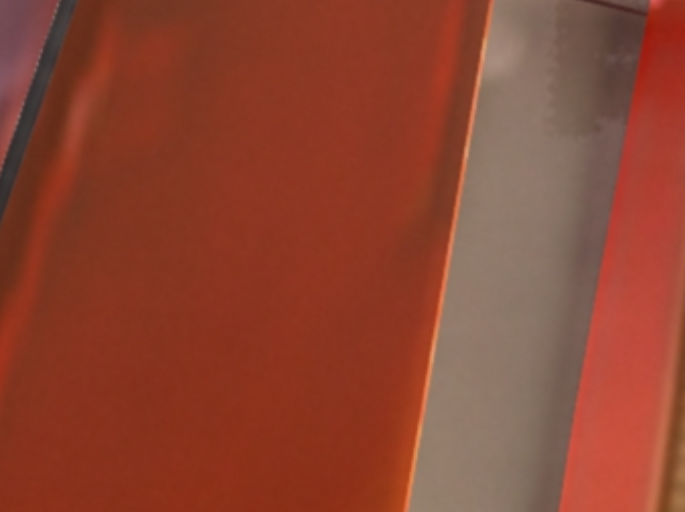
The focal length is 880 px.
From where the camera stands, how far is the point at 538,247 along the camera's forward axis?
1.202ft

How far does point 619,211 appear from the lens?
14.61 inches

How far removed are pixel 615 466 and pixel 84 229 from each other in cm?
29.0

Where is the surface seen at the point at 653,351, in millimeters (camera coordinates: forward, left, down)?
(366, -125, 39)

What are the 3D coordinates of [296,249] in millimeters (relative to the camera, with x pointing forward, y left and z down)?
(127, 7, -1)

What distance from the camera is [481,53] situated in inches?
5.31

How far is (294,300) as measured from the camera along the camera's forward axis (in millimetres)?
126

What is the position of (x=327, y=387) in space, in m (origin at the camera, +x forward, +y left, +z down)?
(0.125, 0.002, 0.019)

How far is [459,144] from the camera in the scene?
0.132 meters

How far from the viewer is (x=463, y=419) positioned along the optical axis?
0.354 metres

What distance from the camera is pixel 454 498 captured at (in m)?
0.350

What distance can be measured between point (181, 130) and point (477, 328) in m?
0.249

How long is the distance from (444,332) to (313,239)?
9.34 inches

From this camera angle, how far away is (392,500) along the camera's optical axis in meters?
0.124

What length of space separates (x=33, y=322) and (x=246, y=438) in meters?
0.034

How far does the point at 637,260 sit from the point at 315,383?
274 millimetres

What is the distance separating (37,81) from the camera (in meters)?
0.117
